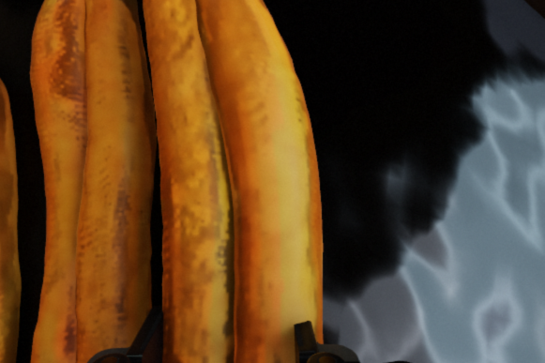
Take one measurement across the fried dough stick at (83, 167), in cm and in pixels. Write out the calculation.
Actual size ~ 5.6 cm
Endpoints: (43, 167), (154, 167)
Size in pixels = 154 - 43 = 111 px
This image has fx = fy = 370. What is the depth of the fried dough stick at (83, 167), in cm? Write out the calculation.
Distance from the camera = focal length * actual size / size in pixels = 370 * 5.6 / 111 = 18.7 cm
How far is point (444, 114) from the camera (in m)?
0.199
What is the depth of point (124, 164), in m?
0.175
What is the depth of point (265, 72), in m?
0.136
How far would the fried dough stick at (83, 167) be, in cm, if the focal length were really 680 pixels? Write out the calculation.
Distance from the camera = focal length * actual size / size in pixels = 680 * 5.6 / 111 = 34.3 cm
